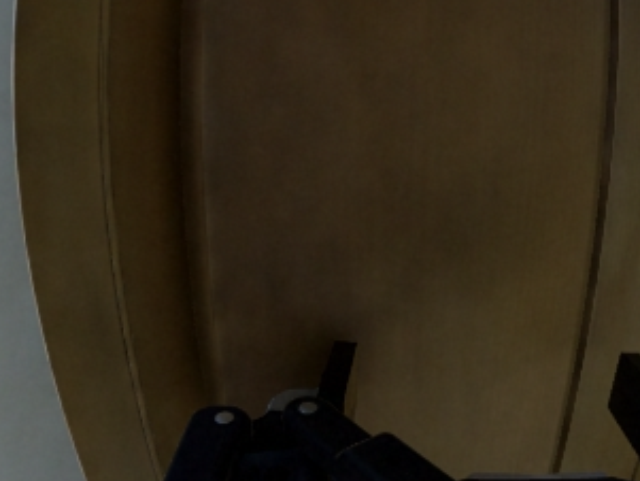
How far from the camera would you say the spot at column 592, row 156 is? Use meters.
About 0.227 meters.

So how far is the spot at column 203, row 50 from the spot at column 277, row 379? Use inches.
About 3.6 inches.

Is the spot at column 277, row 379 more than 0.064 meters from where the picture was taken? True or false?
True.

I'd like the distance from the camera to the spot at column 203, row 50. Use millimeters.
About 115 millimeters.

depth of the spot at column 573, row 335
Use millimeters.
About 251 millimeters.

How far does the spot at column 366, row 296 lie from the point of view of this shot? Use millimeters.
About 158 millimeters.

